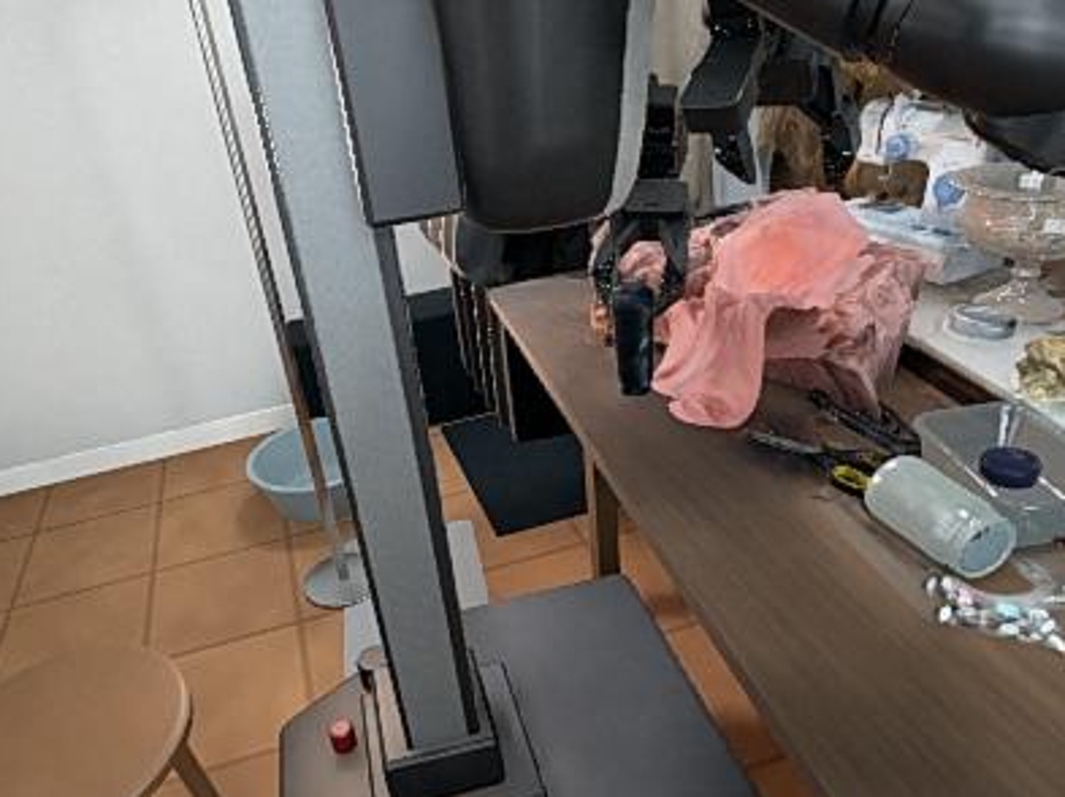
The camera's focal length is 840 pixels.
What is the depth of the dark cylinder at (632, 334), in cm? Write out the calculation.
True size ≈ 13.7 cm
Endpoints: (632, 276), (632, 395)
Size in pixels = 395 − 276 = 119 px
Depth = focal length × true size / size in pixels = 840 × 13.7 / 119 = 96.7 cm
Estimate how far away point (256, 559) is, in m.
2.106
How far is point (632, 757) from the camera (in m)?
1.110
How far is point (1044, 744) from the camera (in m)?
0.573
